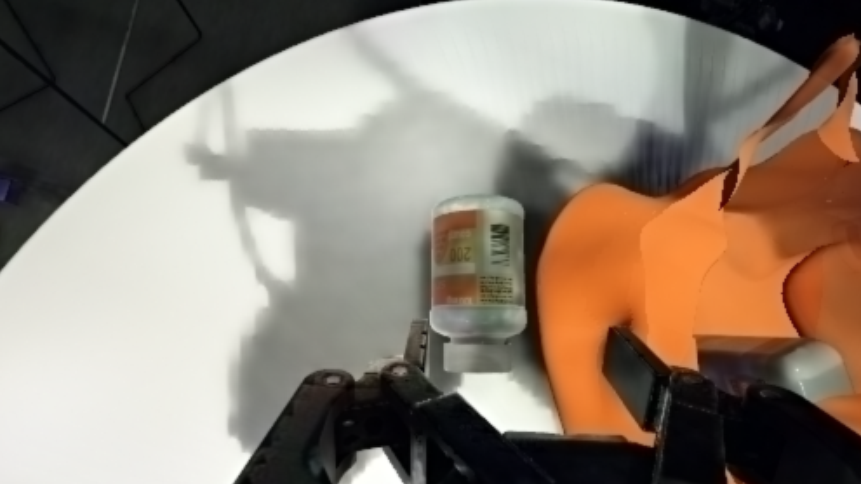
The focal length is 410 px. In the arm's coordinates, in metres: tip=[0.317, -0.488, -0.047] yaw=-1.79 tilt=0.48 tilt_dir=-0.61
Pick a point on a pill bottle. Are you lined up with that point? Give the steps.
Pill bottle: at (479, 296)
Spot straight below the gripper: (478, 336)
Gap right in the image ≈ -0.002 m
Gap up in the image ≈ 0.020 m
Image right, in the arm's axes = (cos(yaw), sin(yaw)) = (cos(-1.79), sin(-1.79)) = (-0.217, -0.976)
Image up, in the arm's axes = (-sin(yaw), cos(yaw)) = (0.976, -0.217)
Move = gap right × image right + gap up × image up = -0.002 × (-0.217, -0.976) + 0.020 × (0.976, -0.217) = (0.020, -0.002) m
Goal = tip + move = (0.317, -0.488) + (0.020, -0.002) = (0.337, -0.490) m
Distance to move = √(0.020² + (-0.002)²) = 0.02010 m
Lined up (within 0.02 m)? 0.02010 ≥ 0.02, so no
